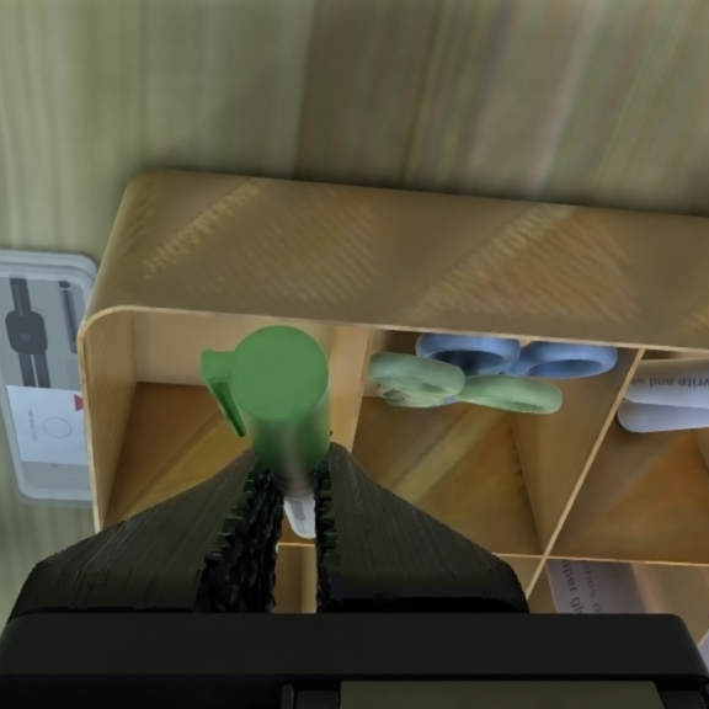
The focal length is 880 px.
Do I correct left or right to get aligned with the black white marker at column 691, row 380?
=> Confirmed: right.
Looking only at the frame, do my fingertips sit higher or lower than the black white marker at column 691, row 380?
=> In the frame, the fingertips appear lower than the black white marker at column 691, row 380.
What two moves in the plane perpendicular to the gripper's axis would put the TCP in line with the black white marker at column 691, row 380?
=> Move the gripper 12 centimeters to the right and 4 centimeters down.
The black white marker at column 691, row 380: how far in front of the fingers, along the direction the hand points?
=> Approx. 11 centimeters.
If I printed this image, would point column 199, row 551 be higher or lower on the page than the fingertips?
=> Point column 199, row 551 is lower in the image.
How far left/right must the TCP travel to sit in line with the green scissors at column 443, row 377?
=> That's 4 centimeters to the right.
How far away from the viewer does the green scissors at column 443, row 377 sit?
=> That's 26 centimeters.
